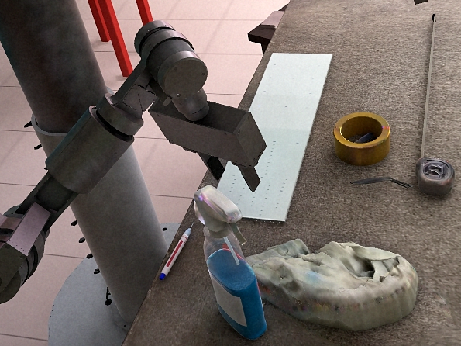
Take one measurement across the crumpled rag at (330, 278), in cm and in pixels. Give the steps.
Actual size ≈ 12.7 cm
Opposite edges: (321, 325), (337, 242)
Size in pixels = √((337 - 321)² + (325 - 242)²) = 85 px
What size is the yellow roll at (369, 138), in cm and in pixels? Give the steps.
Actual size ≈ 10.1 cm
Opposite edges: (333, 140), (389, 138)
Size in pixels = √((389 - 333)² + (140 - 138)²) = 56 px
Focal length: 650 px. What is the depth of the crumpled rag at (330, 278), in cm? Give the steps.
Distance = focal length · actual size / size in pixels = 650 · 12.7 / 85 = 97.1 cm
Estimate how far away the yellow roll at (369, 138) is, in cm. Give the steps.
Distance = focal length · actual size / size in pixels = 650 · 10.1 / 56 = 117.2 cm
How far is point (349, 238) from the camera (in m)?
1.06
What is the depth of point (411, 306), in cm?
94.0
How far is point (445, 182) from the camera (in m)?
1.08
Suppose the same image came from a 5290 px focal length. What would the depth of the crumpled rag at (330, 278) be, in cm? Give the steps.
Distance = focal length · actual size / size in pixels = 5290 · 12.7 / 85 = 790.4 cm
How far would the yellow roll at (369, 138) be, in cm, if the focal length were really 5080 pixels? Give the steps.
Distance = focal length · actual size / size in pixels = 5080 · 10.1 / 56 = 916.2 cm
